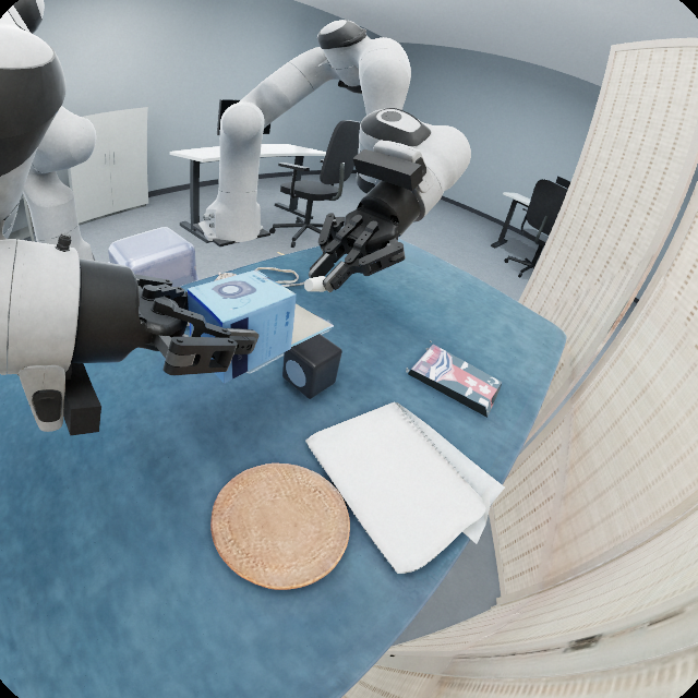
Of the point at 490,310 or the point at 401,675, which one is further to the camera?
the point at 490,310

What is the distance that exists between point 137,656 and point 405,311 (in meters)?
0.74

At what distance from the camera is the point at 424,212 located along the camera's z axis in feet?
1.40

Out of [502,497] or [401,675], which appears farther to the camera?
[502,497]

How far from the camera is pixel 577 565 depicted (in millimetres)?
590

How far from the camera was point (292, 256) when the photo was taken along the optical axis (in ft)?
2.74

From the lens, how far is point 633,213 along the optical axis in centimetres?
58.7

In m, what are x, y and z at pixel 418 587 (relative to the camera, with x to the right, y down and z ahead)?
(0.075, 0.260, 0.291)

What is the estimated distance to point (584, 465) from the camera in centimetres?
70.4

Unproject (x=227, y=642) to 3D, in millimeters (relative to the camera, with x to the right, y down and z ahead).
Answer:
(-116, 281, 213)

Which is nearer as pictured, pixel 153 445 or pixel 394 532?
pixel 394 532

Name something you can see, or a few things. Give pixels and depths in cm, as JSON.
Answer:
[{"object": "brown woven round coaster", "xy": [272, 527], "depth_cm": 31.7}, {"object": "white spiral notebook", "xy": [402, 490], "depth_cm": 36.8}]

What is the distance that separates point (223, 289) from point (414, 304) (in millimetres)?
525

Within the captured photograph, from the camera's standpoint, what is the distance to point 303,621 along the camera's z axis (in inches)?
9.75

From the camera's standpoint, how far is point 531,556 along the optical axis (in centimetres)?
78.4

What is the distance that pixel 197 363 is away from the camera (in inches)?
8.67

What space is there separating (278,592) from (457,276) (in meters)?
0.90

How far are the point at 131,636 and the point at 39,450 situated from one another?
0.28 meters
